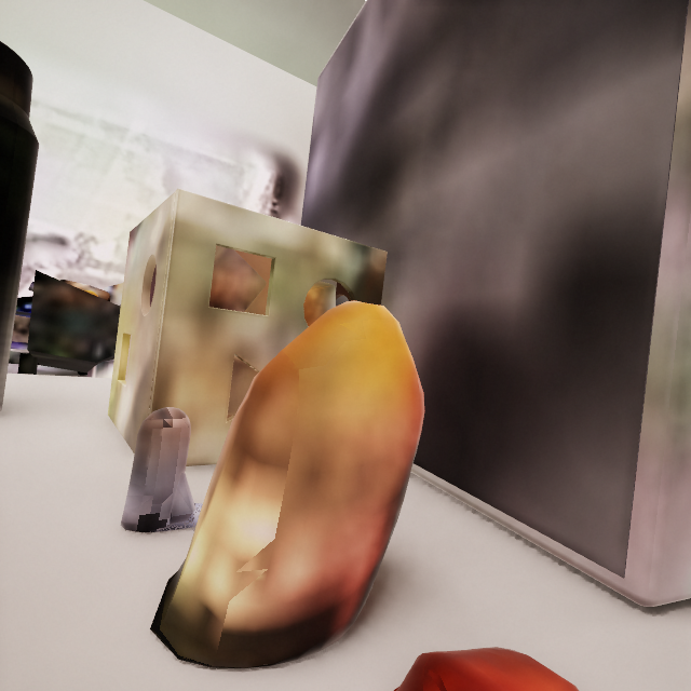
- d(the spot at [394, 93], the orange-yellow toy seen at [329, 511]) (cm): 33.3
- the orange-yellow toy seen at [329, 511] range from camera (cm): 10.1
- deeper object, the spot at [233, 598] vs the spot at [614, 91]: spot at [614, 91]
